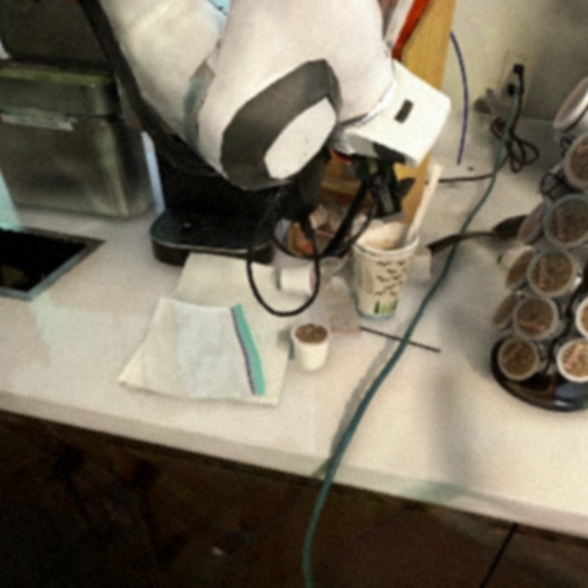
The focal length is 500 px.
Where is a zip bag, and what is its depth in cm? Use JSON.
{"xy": [200, 345], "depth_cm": 62.8}
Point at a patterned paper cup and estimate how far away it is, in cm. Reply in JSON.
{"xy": [381, 300], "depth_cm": 67.7}
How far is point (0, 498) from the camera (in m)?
0.775
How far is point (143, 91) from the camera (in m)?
0.394
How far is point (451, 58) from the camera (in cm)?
116.5
